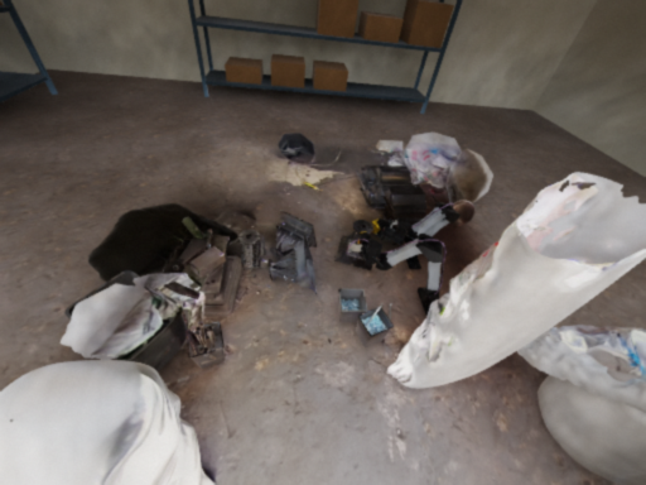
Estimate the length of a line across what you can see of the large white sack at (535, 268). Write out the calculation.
True size ≈ 98.9 cm
Endpoints: (392, 377), (629, 197)
Size in pixels = √((629 − 392)² + (377 − 197)²) = 298 px
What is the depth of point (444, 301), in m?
1.082
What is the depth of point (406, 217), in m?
1.792
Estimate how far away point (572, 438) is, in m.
1.012
